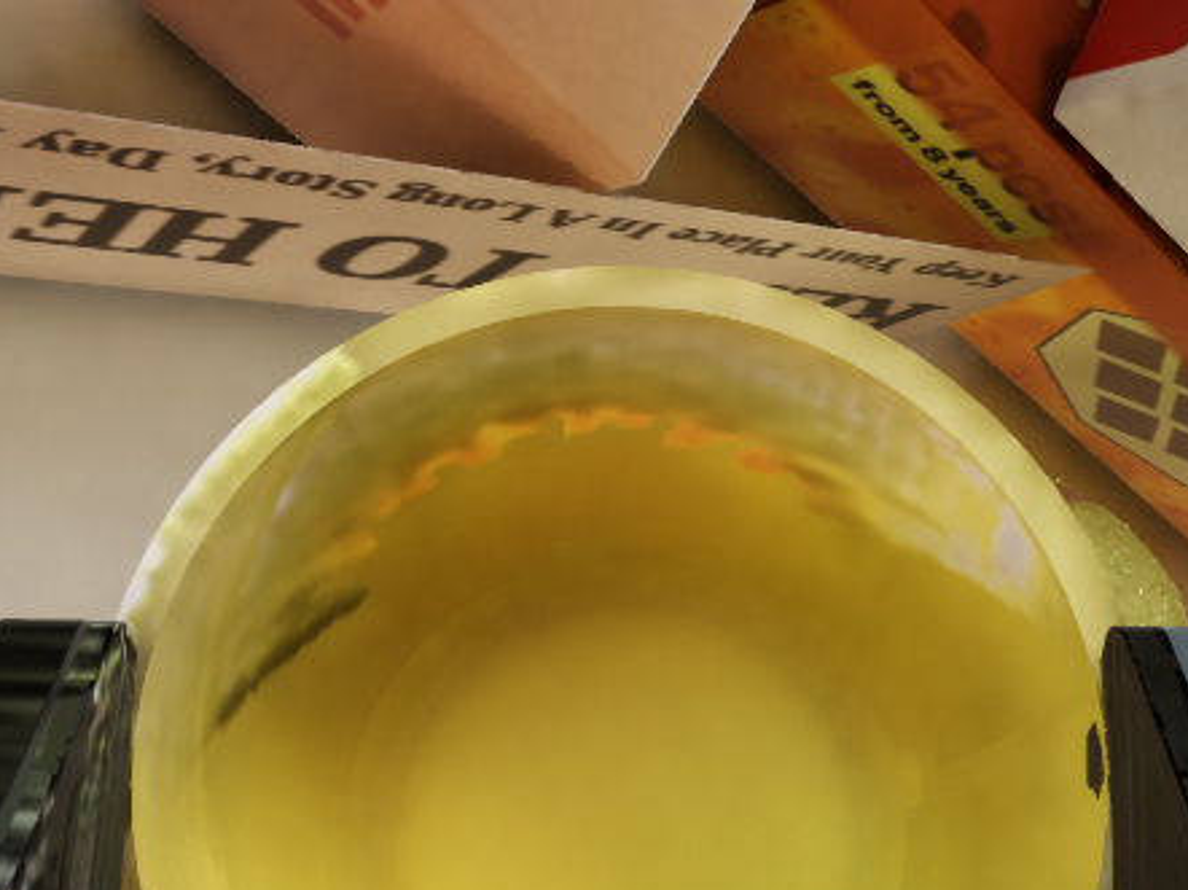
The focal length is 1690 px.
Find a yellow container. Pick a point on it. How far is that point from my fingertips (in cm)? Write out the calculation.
Where the fingertips would meet: at (619, 700), depth ≈ 10.2 cm
Yellow container: at (587, 762), depth ≈ 12.7 cm
Ahead = object depth − fingertip depth = 12.7 − 10.2 = 2.5 cm
Right of the fingertips ≈ -0.3 cm
Down from the fingertips ≈ 0.6 cm
Straight-line distance = √(ahead² + right² + down²) = √(2.5² + (-0.3)² + 0.6²) = 2.6 cm
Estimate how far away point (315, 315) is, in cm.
20.7
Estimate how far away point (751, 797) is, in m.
0.126
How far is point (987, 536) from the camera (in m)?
0.104
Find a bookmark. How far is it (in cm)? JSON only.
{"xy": [87, 200], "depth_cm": 16.5}
